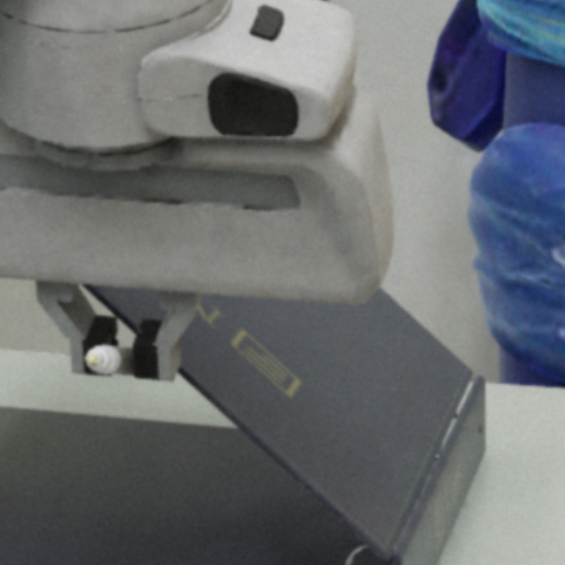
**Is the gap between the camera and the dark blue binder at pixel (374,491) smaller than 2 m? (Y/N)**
Y

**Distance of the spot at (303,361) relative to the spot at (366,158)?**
0.24 m

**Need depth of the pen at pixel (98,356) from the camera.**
1.21 m

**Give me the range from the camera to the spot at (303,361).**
1.42 m

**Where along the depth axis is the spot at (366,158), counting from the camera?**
1.20 m

